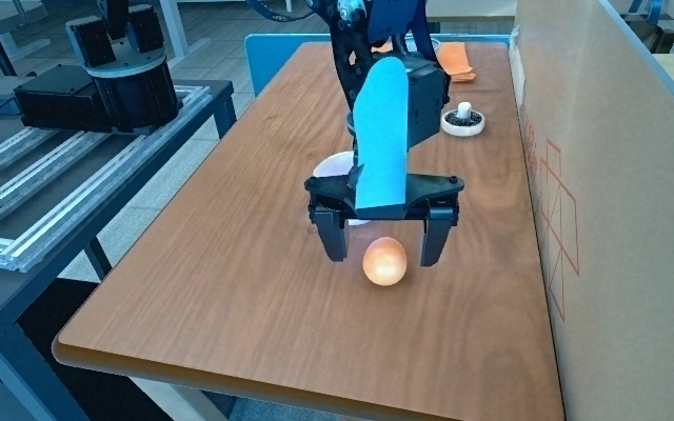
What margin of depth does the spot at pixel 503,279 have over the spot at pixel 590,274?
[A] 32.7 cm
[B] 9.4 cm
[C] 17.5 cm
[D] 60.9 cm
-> B
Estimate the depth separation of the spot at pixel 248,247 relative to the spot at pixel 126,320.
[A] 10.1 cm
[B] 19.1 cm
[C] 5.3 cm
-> C
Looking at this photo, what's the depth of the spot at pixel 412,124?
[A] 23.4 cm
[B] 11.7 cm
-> A
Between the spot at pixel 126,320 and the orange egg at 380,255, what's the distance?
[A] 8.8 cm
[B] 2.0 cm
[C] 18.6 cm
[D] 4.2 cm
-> C
